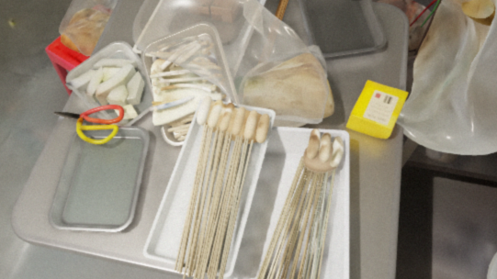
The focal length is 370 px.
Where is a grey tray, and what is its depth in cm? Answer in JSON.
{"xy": [82, 206], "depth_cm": 78.1}
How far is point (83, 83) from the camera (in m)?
0.899
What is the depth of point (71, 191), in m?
0.797
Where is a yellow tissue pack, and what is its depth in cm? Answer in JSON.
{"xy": [372, 110], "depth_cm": 77.8}
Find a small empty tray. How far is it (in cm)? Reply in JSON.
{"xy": [338, 30], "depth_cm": 94.1}
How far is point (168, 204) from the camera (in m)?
0.682
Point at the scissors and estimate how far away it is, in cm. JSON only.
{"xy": [73, 116], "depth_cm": 85.0}
